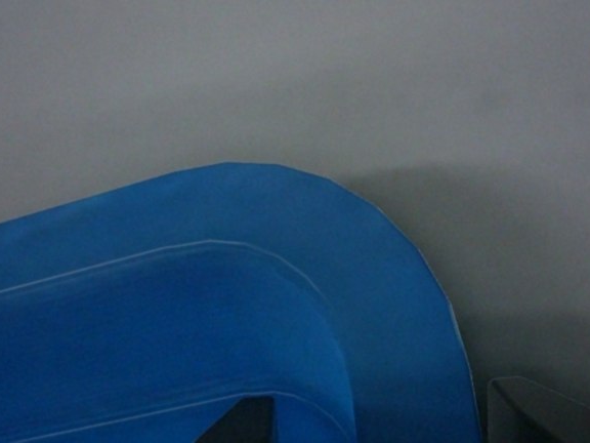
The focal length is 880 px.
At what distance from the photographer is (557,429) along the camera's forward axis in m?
0.087

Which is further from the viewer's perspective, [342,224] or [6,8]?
[6,8]

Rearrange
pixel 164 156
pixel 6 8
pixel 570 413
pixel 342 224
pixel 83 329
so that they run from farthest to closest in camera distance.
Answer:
pixel 6 8 > pixel 164 156 > pixel 83 329 > pixel 342 224 > pixel 570 413

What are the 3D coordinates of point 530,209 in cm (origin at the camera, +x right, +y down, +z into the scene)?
(3.8, -0.2, 14.1)

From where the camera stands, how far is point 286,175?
11.9cm

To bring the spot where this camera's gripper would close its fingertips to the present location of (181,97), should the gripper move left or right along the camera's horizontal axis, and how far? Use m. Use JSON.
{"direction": "left", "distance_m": 0.034}

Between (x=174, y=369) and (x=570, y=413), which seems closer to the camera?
(x=570, y=413)

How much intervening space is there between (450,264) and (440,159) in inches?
0.77

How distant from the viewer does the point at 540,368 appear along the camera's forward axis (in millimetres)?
130

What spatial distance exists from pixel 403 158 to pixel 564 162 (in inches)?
1.10

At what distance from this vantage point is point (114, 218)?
12.7 cm

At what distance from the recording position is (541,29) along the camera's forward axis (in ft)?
0.504

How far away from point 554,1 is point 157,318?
8.8cm

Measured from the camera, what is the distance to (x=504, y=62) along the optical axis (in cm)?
15.4

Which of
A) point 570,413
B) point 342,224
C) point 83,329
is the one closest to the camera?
point 570,413

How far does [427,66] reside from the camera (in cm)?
16.0

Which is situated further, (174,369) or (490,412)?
(174,369)

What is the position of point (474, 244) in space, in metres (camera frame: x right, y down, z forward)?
(0.029, 0.004, 0.142)

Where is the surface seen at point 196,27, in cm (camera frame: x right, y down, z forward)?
(-2.1, -4.1, 18.9)

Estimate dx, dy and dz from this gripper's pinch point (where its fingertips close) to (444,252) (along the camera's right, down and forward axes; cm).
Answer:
(1.3, -2.1, 3.4)

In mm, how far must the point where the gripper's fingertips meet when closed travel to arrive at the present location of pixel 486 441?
26

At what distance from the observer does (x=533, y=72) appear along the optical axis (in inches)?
5.93

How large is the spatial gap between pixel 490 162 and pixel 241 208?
4.9cm

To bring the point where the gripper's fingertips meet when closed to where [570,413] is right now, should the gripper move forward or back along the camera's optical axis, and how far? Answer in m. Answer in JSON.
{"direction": "back", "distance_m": 0.019}

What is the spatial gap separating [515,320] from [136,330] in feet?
0.190

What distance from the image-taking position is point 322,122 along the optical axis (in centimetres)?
16.5
